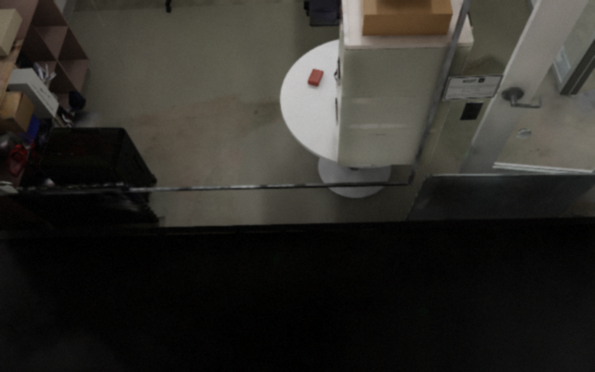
Which is closer to the camera if you compare the white storage cabinet at [393, 96] and the spot at pixel [308, 361]? the white storage cabinet at [393, 96]
How do the spot at pixel [187, 220] and the spot at pixel [174, 84] compare, which is closer to the camera? the spot at pixel [187, 220]
Give me the range from the camera to the spot at pixel [367, 192]. approximately 3.23 meters
